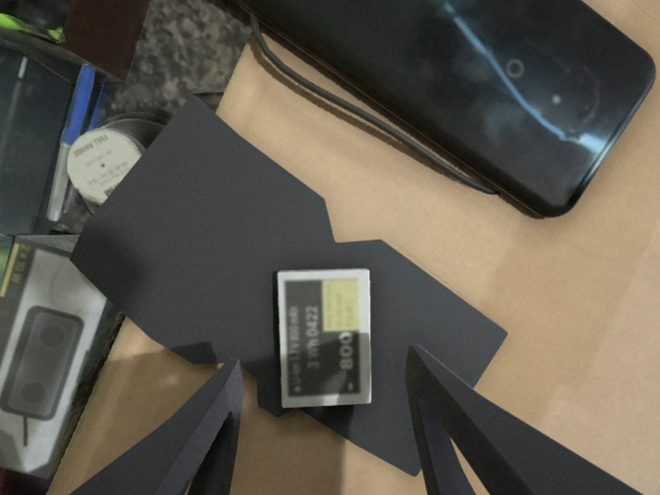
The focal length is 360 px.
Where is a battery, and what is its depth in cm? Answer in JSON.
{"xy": [322, 371], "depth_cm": 13.4}
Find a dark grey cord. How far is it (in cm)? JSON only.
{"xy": [270, 57], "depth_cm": 12.5}
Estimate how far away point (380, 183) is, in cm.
13.8
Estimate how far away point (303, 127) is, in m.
0.13
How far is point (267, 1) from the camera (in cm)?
12.2
